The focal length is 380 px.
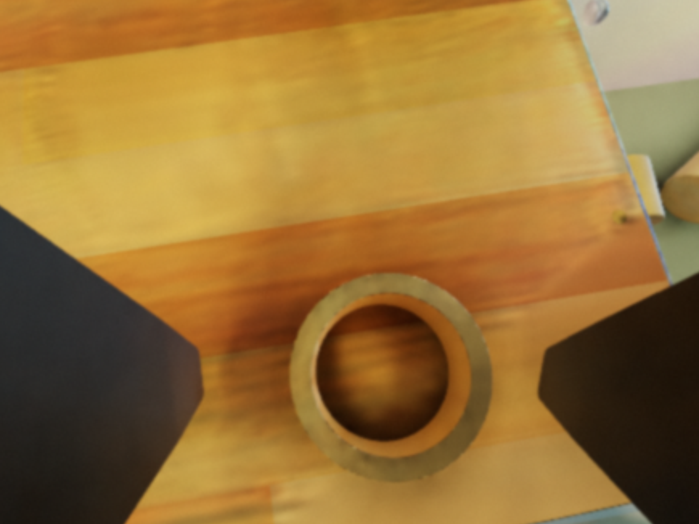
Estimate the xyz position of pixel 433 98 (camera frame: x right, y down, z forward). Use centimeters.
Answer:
(2.4, -4.6, 11.2)

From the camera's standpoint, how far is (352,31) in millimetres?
117

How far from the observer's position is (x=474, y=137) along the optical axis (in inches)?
4.30

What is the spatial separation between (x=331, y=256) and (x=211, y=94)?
59 millimetres

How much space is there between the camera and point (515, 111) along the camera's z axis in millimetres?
112

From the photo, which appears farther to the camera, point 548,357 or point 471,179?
point 471,179

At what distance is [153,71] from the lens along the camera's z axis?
4.39 inches

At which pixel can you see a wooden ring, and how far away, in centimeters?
(431, 304), 8.0 centimeters

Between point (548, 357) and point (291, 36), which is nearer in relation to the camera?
point (548, 357)

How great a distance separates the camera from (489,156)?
0.108m

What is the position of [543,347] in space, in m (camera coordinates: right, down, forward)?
(0.047, 0.021, 0.095)

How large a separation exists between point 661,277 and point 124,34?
0.163 meters

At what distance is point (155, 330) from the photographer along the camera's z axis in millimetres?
60

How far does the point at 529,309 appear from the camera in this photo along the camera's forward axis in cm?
9.7

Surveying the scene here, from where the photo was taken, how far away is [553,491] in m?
0.086
